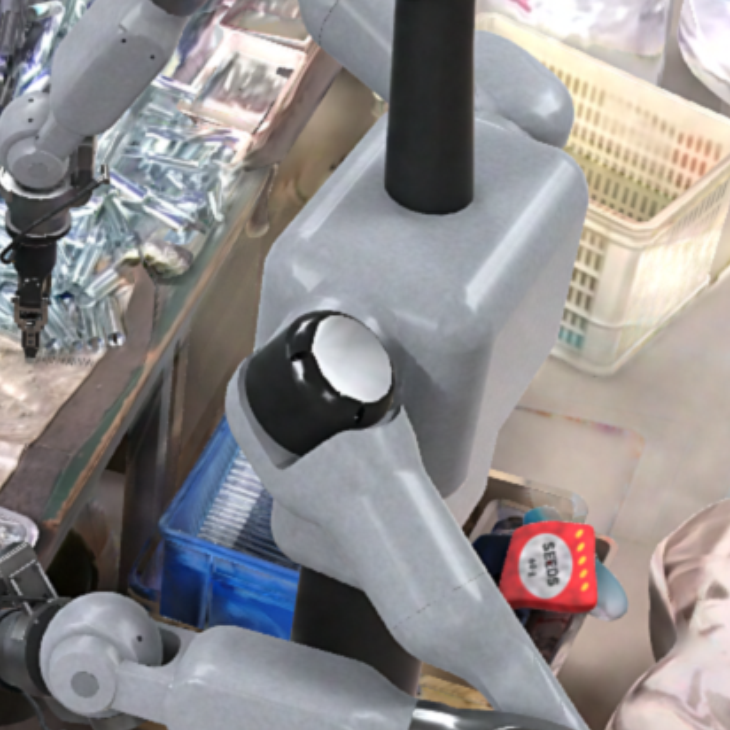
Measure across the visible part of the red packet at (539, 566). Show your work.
Physical span ≈ 10.7 cm
Edges: (503, 566), (595, 566)
Span in pixels = 595 - 503 = 92 px
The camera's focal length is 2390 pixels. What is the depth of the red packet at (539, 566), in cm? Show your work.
Distance from the camera = focal length * physical span / span in pixels = 2390 * 10.7 / 92 = 278.0 cm
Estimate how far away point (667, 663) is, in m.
2.830
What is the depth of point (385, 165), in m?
1.949
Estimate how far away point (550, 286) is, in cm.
199.6
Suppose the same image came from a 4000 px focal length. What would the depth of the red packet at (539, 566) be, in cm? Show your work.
Distance from the camera = focal length * physical span / span in pixels = 4000 * 10.7 / 92 = 465.2 cm
